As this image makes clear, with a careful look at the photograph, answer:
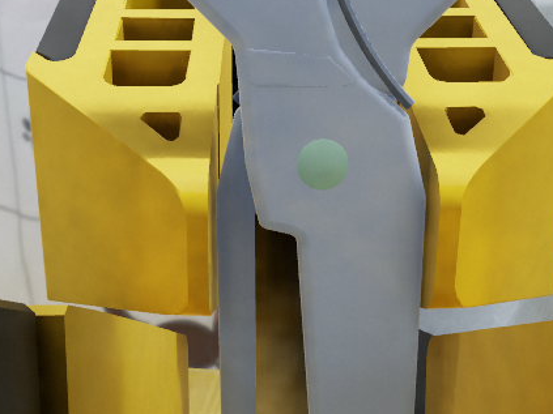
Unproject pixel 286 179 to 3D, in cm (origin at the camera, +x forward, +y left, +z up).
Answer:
(7.1, -0.1, 0.3)

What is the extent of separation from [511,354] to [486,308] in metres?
0.305

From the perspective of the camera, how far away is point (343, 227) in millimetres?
73

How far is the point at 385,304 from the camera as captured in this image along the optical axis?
2.96 inches

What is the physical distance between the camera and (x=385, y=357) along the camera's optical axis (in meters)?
0.077

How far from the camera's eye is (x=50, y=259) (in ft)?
0.300

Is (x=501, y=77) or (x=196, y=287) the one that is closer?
(x=196, y=287)

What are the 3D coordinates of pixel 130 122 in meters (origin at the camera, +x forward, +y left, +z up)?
(0.076, 0.016, 0.010)

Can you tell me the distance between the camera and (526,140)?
0.257 feet

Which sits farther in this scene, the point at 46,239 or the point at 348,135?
the point at 46,239

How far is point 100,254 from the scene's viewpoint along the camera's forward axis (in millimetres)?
81

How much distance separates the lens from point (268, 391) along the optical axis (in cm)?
8.0

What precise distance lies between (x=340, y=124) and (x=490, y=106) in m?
0.021

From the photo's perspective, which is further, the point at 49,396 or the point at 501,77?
the point at 501,77

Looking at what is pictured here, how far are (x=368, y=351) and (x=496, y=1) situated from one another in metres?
0.061

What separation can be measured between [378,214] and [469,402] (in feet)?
0.069

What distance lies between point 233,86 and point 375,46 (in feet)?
0.257

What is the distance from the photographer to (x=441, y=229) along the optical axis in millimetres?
69

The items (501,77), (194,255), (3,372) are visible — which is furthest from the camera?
(501,77)

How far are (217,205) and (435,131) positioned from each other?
0.084 ft

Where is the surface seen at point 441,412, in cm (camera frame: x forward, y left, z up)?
(8.1, -1.9, -2.4)

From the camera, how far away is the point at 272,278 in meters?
0.076

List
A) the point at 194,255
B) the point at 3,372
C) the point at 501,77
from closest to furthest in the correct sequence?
the point at 3,372
the point at 194,255
the point at 501,77
